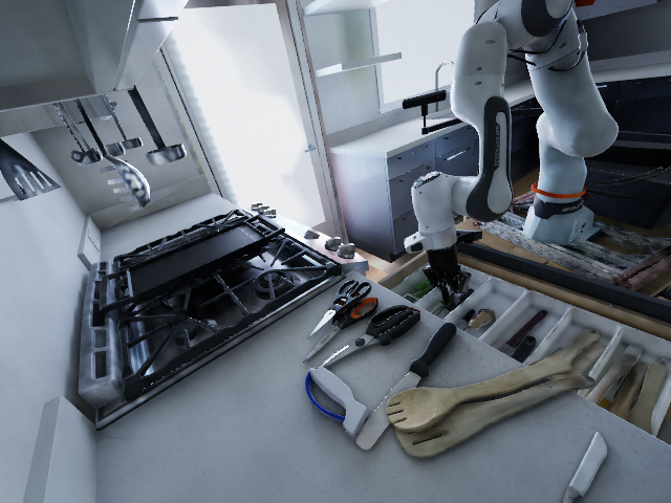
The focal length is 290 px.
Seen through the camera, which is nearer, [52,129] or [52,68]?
[52,68]

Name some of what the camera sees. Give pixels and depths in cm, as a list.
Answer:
- open kitchen drawer [643, 311]: 61.1 cm
- black griddle [145, 274]: 88.0 cm
- slotted turner [11, 170]: 37.0 cm

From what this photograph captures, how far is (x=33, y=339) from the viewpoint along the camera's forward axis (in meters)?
0.538

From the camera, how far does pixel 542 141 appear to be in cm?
84.1

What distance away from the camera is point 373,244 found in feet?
8.042

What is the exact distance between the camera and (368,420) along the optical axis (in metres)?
0.446

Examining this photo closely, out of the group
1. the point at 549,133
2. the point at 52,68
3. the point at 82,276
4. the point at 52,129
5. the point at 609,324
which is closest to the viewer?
the point at 52,68

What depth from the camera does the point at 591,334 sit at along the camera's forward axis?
2.165 ft

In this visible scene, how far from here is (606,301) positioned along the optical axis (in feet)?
2.154

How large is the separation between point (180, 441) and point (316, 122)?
7.124 feet

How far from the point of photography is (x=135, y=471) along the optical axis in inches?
17.89

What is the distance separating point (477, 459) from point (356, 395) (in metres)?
0.189

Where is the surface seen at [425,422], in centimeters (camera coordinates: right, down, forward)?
(12.9, 24.7, 41.8)

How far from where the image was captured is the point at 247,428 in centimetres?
48.0

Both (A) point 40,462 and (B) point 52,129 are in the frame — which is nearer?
(A) point 40,462

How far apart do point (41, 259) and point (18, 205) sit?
0.182 m

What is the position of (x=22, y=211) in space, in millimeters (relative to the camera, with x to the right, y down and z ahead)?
(-860, -111, 797)

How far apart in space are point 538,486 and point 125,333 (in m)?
0.819
